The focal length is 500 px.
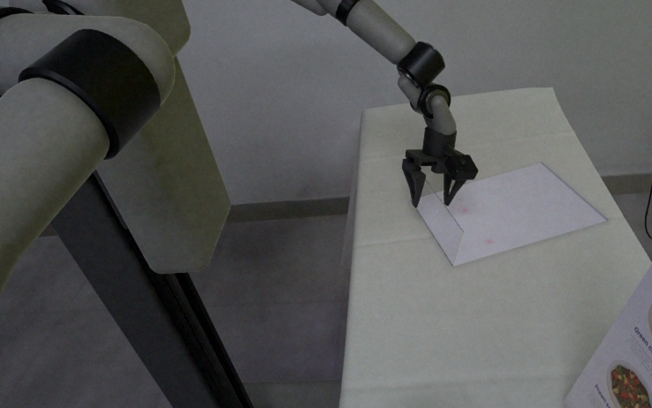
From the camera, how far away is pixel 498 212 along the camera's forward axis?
3.112ft

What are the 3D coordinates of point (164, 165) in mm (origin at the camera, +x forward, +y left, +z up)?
(622, 201, 48)

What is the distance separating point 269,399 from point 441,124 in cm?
92.1

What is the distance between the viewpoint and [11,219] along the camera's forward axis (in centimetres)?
31.9

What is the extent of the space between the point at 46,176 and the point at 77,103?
58mm

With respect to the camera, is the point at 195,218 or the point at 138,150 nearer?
the point at 138,150

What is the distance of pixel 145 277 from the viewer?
791mm

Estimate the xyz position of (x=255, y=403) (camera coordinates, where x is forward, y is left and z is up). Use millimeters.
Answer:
(1366, 192, -547)

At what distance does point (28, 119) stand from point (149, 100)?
94 millimetres

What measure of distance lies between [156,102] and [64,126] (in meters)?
0.09

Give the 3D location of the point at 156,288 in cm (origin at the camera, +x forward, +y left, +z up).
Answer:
(81.0, 27.5, -13.7)

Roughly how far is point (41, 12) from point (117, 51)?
6.28 inches

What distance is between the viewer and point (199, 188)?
71.1cm

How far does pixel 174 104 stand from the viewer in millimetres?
659

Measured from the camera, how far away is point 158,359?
920mm

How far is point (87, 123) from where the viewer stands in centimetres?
36.0

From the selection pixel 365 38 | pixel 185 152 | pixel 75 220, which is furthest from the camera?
pixel 365 38

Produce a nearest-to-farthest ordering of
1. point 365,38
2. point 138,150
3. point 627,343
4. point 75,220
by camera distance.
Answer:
point 627,343 → point 138,150 → point 75,220 → point 365,38

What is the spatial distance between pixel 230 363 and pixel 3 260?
31.33 inches

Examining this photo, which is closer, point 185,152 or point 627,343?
point 627,343

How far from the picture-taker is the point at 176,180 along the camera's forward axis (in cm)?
64.5

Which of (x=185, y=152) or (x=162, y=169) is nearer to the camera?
(x=162, y=169)

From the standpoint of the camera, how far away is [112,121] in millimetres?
374
